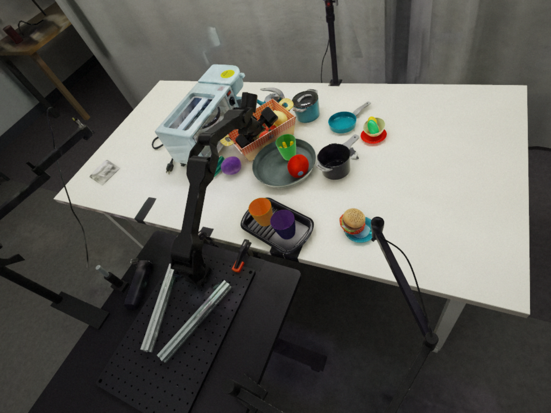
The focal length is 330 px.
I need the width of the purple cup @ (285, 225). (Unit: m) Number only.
0.080
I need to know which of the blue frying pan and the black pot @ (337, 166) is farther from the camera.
blue frying pan
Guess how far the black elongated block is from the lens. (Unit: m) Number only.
1.043
